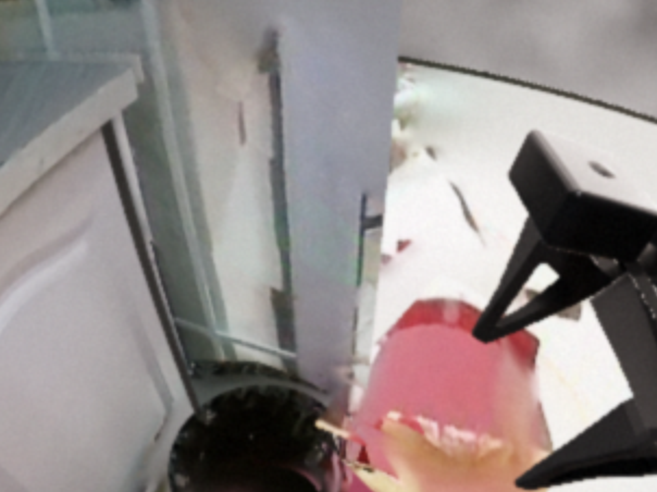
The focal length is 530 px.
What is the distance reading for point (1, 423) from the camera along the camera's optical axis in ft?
1.453

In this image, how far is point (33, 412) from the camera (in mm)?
491

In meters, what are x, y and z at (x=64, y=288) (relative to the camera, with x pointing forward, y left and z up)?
(0.516, 0.282, -0.040)

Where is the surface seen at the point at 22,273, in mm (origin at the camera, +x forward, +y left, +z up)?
(452, 295, -19)

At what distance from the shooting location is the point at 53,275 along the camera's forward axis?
496mm

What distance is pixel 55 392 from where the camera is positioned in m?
0.524

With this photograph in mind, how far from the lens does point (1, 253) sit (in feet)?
1.380

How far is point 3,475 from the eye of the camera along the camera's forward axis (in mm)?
448

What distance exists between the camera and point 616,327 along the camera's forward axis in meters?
0.189

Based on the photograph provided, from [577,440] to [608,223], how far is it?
3.76 inches

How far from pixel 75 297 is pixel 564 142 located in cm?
52.2

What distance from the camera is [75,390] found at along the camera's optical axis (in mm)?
558

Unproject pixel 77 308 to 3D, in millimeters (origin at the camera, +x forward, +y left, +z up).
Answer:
(542, 281, -64)

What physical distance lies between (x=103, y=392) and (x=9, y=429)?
0.165m

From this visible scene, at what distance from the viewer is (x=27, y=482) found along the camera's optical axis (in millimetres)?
486

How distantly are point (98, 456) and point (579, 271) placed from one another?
62.9 centimetres

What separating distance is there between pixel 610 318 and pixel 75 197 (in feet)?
1.628
